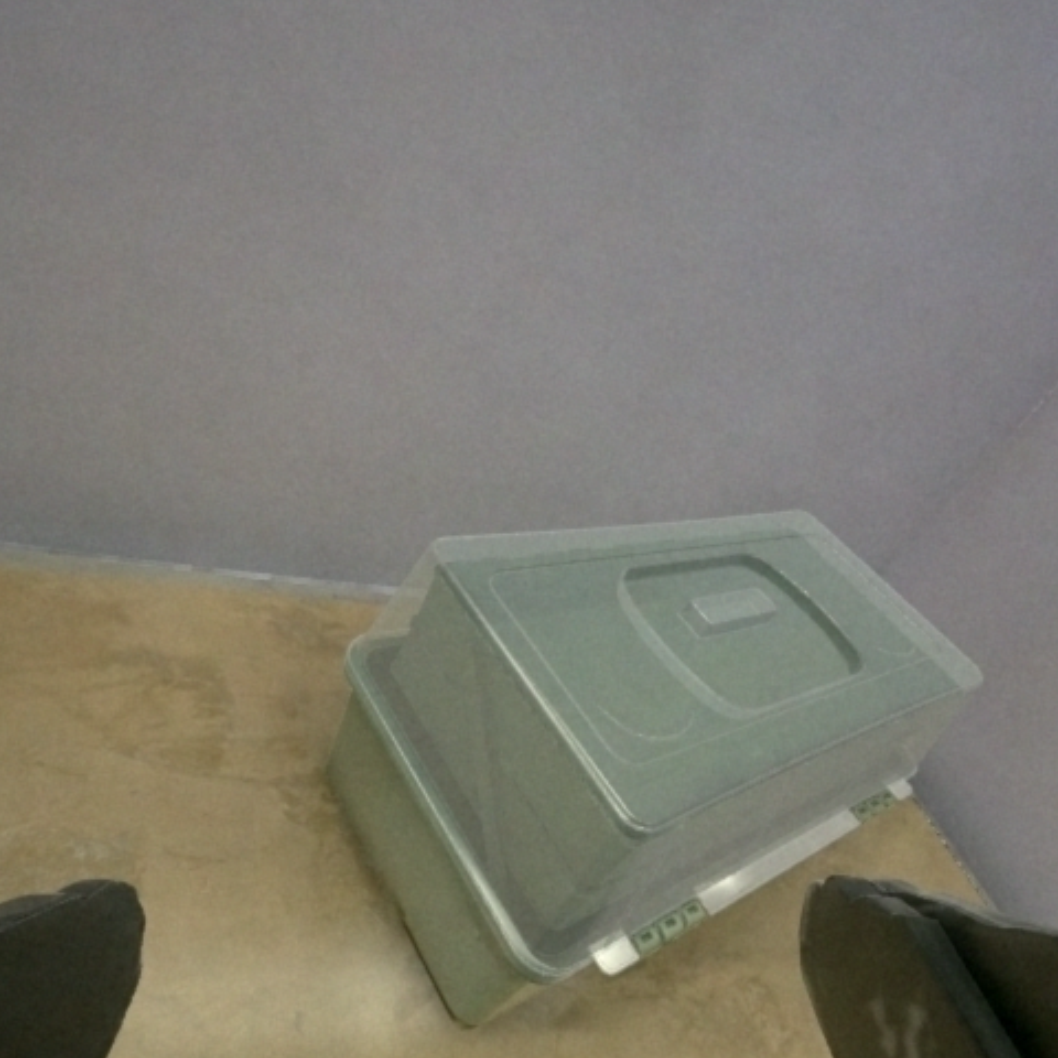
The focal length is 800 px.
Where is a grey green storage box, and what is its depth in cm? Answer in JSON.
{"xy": [576, 774], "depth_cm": 35.4}
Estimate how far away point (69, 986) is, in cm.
8.0
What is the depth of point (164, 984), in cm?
41.4
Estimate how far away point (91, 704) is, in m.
0.513
